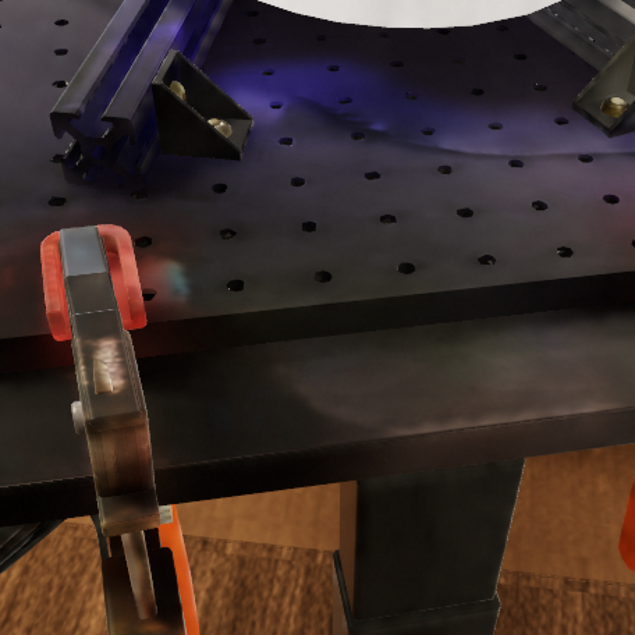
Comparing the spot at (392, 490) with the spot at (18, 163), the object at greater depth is the spot at (392, 490).
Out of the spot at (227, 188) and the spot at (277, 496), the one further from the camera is the spot at (277, 496).
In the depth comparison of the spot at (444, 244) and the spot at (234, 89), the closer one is the spot at (444, 244).
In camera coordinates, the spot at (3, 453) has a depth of 10.0in.
